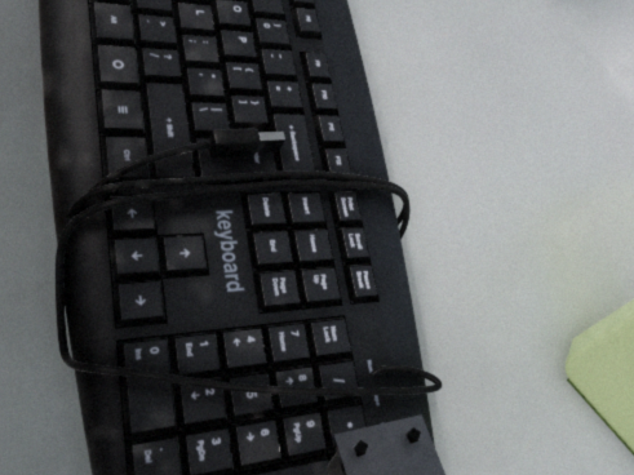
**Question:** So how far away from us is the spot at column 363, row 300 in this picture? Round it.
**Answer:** About 28 centimeters.

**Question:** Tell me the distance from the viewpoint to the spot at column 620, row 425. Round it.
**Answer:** About 36 centimeters.

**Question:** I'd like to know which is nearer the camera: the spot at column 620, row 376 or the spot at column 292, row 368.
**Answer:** The spot at column 292, row 368.

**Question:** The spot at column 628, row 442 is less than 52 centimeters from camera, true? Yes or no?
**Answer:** Yes.

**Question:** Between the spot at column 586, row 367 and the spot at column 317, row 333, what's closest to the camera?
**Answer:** The spot at column 317, row 333.

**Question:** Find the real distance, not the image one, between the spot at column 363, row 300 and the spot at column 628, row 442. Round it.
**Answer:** About 22 centimeters.

